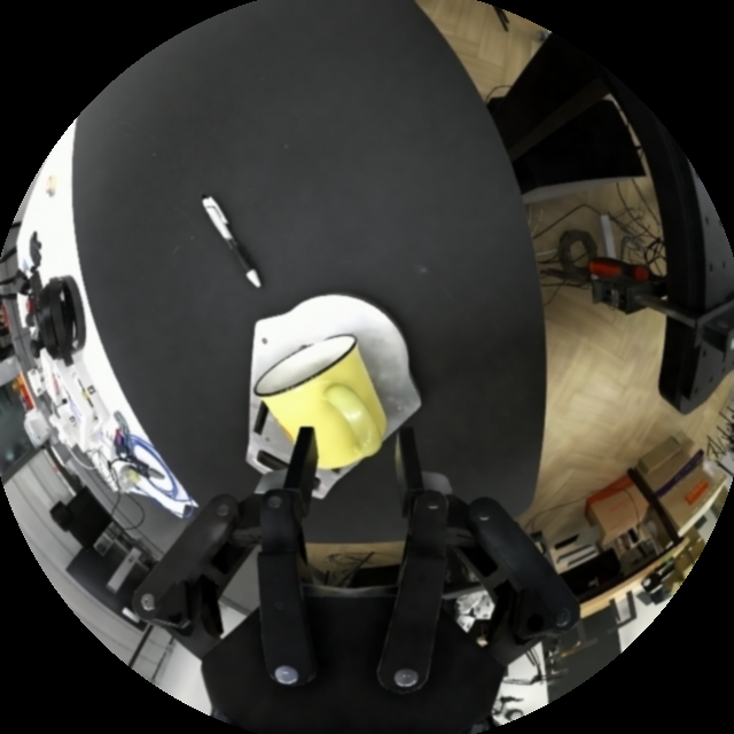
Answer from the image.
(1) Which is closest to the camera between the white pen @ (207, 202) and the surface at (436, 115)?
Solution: The surface at (436, 115), by the look of it.
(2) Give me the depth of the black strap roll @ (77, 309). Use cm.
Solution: That's 31.3 centimeters.
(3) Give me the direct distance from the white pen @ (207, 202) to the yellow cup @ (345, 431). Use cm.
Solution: approx 28.1 centimeters
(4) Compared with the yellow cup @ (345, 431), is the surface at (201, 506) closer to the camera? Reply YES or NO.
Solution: NO
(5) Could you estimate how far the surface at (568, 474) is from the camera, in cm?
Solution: Around 121.5 centimeters.
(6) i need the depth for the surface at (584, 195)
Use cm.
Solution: That's 66.5 centimeters.
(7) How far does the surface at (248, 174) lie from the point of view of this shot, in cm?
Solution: The surface at (248, 174) sits about 20.8 centimeters away.
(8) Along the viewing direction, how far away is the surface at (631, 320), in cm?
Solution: Looks like 82.2 centimeters.
